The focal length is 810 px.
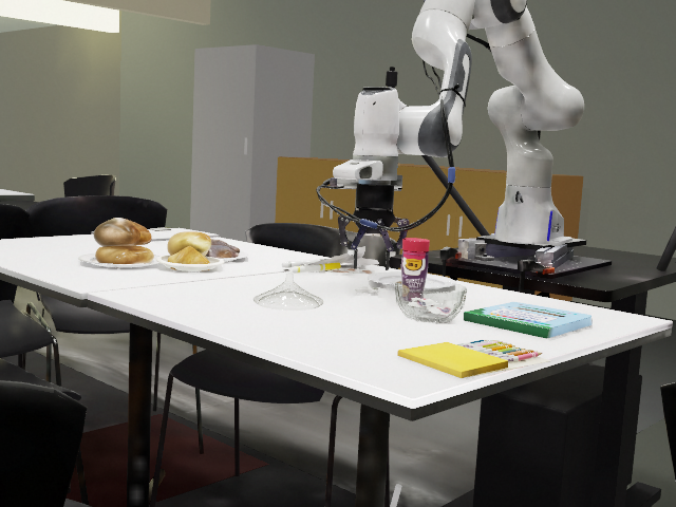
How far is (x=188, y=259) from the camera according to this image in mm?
1753

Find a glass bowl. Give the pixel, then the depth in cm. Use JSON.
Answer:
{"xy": [435, 307], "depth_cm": 133.0}

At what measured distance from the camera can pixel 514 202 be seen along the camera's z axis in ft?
6.52

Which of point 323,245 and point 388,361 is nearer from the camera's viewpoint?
point 388,361

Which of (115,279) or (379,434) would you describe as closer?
(379,434)

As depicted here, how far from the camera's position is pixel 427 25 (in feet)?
5.44

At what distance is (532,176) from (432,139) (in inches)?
20.25

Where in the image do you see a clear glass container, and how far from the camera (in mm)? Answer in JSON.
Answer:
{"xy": [292, 295], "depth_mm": 1415}

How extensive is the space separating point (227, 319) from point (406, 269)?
14.54 inches

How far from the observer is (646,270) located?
2.03 metres

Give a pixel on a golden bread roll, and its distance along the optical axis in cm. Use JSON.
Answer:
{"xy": [175, 246], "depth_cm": 178.0}

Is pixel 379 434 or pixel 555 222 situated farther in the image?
pixel 555 222

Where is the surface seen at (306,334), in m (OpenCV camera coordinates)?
(-0.047, 0.123, 1.229)

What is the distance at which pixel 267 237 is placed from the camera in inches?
92.14

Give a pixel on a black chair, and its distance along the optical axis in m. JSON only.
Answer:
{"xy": [276, 387], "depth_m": 1.916}

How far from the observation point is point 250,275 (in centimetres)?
174.2

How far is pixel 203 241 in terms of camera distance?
1.78 m

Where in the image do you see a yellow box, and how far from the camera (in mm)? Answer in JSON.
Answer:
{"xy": [440, 353], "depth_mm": 1116}

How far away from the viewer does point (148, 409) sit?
6.623 feet

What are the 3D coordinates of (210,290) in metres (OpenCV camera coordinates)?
(-0.242, 0.071, 1.535)

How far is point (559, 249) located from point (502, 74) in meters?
0.44

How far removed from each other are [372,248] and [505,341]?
40.01 inches
